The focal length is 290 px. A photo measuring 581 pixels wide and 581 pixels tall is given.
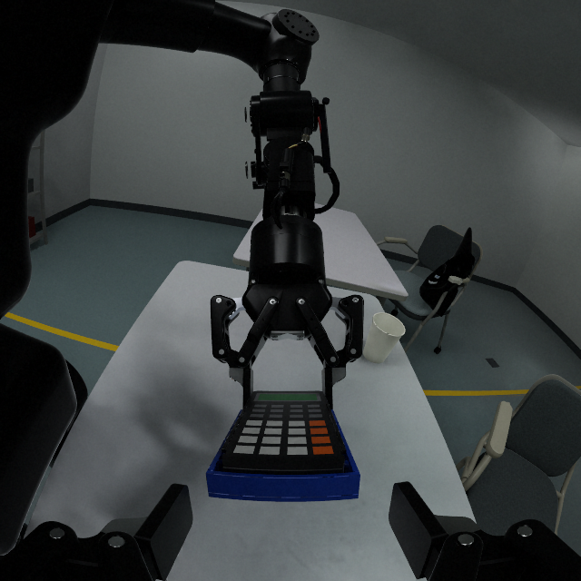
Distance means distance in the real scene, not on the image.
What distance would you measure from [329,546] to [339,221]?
5.096ft

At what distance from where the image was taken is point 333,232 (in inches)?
54.63

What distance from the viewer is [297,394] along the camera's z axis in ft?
0.786

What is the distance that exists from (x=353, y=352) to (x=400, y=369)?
0.406 meters

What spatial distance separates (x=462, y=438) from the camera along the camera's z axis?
4.284ft

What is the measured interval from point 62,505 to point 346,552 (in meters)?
0.345

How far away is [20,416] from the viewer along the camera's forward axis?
0.591ft

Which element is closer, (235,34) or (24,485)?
(24,485)

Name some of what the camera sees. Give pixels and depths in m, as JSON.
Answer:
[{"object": "cup", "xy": [387, 325], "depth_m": 0.606}, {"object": "calculator", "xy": [284, 424], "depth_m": 0.170}]

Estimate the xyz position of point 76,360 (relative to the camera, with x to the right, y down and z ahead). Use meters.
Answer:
(-1.112, 0.366, 1.205)

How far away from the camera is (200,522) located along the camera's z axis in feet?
0.825

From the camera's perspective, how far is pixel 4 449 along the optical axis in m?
0.146

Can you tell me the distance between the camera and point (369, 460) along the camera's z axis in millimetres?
376

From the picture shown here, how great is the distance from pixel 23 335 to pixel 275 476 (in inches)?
13.88

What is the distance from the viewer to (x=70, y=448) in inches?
10.61

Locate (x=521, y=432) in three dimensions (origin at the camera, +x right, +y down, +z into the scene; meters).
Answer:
(0.819, 0.504, 0.719)

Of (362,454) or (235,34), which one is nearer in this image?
(235,34)

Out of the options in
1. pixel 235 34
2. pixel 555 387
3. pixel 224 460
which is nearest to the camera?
pixel 224 460
